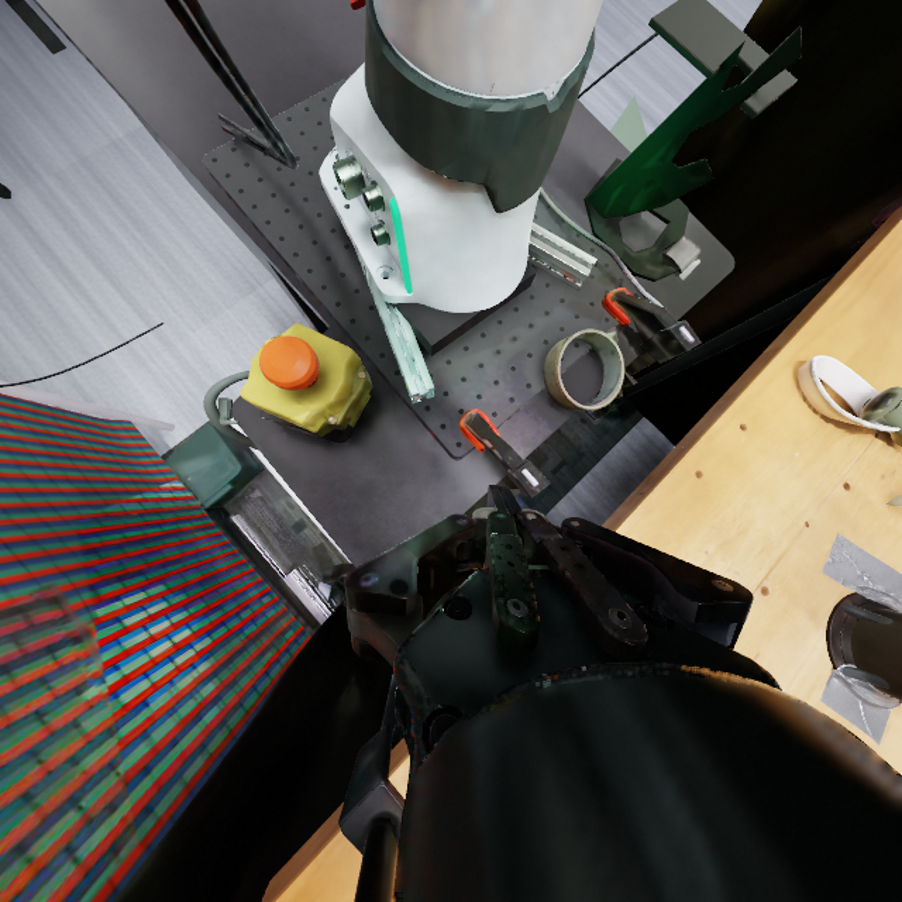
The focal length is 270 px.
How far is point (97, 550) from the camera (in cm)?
56.6
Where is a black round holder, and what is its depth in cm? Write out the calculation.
Position in the image: (871, 651)
Edges: (860, 729), (862, 549)
Apparent size = √((862 - 860)² + (729 - 549)²) = 180 px
Actual size ≈ 17.5 cm
Depth = focal length × actual size / apparent size = 270 × 17.5 / 180 = 26.2 cm
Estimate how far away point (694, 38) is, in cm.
21.1
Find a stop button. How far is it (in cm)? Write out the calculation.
Position in the image: (319, 385)
Edges: (287, 428), (330, 338)
Apparent size = √((330 - 287)² + (428 - 338)²) = 100 px
Actual size ≈ 9.0 cm
Depth = focal length × actual size / apparent size = 270 × 9.0 / 100 = 24.3 cm
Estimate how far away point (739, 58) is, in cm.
21.3
